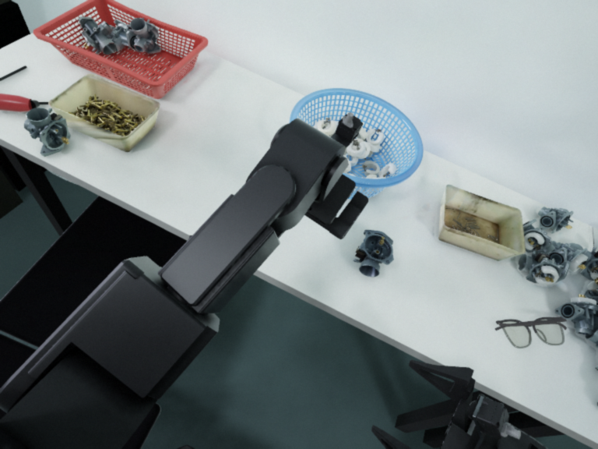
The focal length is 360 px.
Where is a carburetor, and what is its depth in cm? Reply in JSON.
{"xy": [552, 217], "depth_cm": 80.0}
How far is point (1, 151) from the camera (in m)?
1.30
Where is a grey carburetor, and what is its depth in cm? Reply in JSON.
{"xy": [37, 122], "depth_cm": 63.4}
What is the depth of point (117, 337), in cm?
30.4
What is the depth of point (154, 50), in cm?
90.6
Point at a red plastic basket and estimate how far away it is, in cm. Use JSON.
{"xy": [88, 54], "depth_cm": 76.0}
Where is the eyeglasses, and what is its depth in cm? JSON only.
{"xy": [515, 328], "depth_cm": 67.1}
